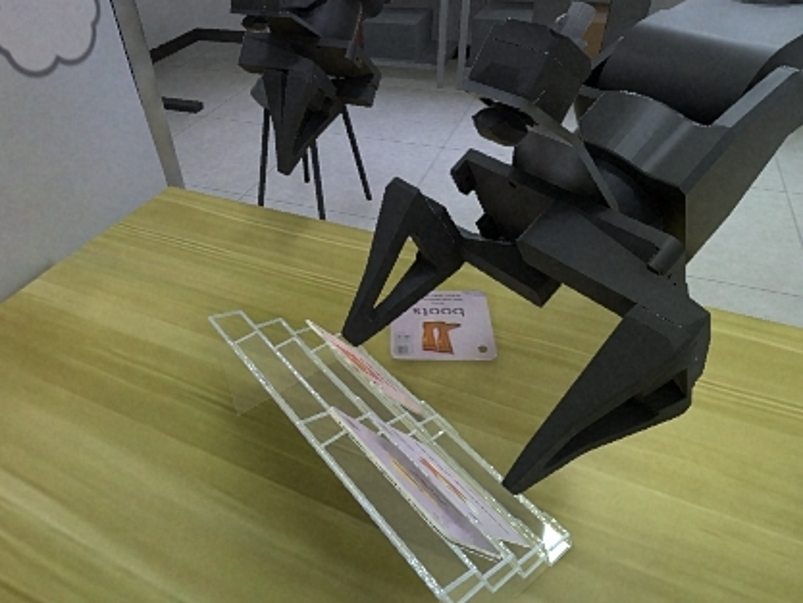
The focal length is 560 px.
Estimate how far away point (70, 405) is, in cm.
40.7
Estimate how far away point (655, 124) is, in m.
0.214
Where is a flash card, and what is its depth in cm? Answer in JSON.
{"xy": [438, 515], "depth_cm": 22.3}
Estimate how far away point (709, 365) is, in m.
0.401
